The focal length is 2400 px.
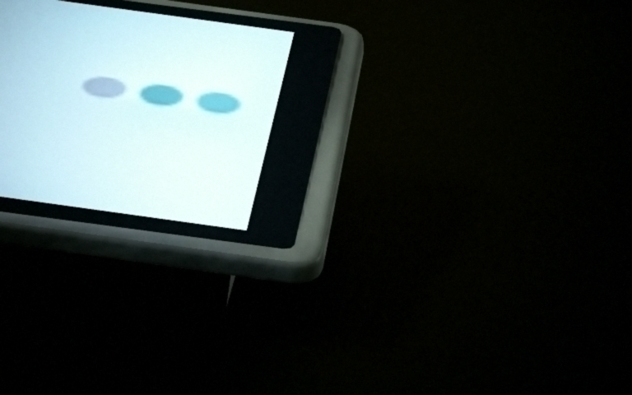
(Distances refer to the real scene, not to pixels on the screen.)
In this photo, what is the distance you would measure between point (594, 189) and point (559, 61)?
19.1 centimetres

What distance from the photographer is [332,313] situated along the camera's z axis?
1029mm

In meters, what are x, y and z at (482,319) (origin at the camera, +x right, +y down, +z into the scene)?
(0.073, 0.053, 1.043)

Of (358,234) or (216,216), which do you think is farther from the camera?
(358,234)

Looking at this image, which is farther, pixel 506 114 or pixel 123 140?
pixel 506 114

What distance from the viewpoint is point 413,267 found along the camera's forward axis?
1085mm

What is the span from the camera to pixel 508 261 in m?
1.105

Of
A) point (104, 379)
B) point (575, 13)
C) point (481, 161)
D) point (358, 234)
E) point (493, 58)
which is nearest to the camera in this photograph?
point (104, 379)

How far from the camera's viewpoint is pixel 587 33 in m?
1.430

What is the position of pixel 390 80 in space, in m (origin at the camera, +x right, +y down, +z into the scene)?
(0.041, -0.064, 1.310)

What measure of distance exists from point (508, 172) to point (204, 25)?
185mm

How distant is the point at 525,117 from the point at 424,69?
0.077 m

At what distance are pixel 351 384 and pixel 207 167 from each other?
0.122 meters

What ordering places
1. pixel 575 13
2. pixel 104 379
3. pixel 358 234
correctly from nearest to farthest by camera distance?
pixel 104 379 < pixel 358 234 < pixel 575 13

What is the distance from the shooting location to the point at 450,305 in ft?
3.452

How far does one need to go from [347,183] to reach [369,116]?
0.095 meters

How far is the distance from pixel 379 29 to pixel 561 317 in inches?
14.60

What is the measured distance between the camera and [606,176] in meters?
1.219

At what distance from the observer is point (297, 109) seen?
1.073 m

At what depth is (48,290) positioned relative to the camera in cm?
101.4

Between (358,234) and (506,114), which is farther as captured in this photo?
(506,114)

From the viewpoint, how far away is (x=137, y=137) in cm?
104.2

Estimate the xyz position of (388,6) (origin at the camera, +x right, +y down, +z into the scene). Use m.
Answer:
(0.043, -0.114, 1.427)
